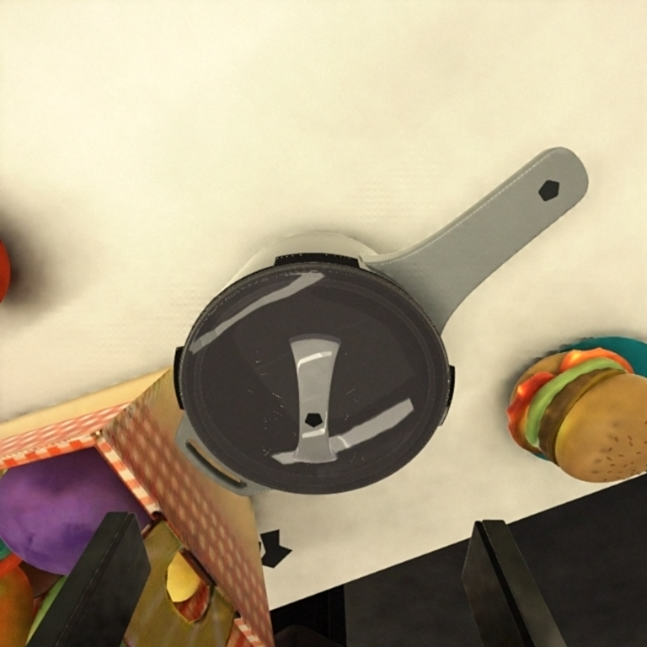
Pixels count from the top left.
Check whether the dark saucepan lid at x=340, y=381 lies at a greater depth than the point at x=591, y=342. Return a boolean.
false
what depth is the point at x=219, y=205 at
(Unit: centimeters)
Estimated at 21.0cm.
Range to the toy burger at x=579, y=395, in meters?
I'd estimate 0.203m.
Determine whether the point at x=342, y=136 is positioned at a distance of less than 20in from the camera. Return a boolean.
true
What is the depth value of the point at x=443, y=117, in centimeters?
About 19.2cm from the camera.
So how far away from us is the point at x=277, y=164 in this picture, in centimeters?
That's 20.1cm.
